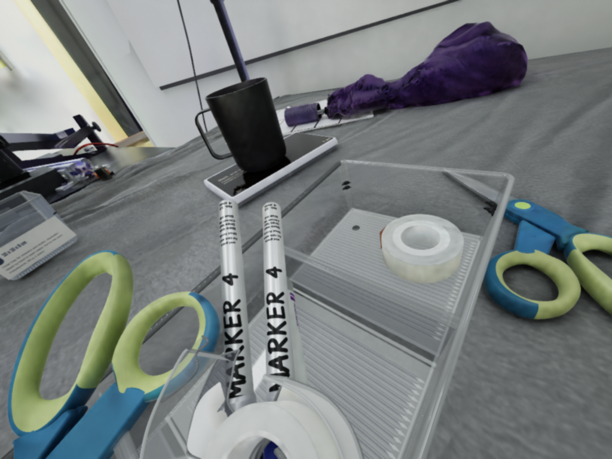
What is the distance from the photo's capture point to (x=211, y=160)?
505 millimetres

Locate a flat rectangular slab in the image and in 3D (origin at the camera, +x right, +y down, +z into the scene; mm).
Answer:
(245,190), at (-78, -50, 314)

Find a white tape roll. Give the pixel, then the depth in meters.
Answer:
(421, 232), 0.185 meters

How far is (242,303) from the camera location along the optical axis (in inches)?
5.16

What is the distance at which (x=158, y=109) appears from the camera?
4.605 ft

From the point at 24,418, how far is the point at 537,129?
46.9 centimetres

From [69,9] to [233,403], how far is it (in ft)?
6.895

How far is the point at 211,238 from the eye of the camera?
283 mm

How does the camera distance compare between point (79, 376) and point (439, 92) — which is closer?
point (79, 376)

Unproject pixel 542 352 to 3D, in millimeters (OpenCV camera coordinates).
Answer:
(121, 63, 123)

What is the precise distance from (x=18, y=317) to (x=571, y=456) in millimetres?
438

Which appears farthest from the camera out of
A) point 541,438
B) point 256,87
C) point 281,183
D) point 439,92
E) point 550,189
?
point 439,92

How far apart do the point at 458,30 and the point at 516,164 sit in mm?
328

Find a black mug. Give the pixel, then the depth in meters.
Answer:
[251,146], 0.316 meters

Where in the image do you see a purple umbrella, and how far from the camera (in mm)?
(479,73), 387 mm

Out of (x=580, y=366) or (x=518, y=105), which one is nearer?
(x=580, y=366)

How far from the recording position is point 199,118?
1.233 meters

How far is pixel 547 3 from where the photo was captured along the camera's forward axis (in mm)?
432

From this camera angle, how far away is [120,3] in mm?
1032

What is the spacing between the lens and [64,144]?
0.829 meters

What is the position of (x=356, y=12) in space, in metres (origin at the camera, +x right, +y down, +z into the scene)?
(0.124, -0.533, 0.593)
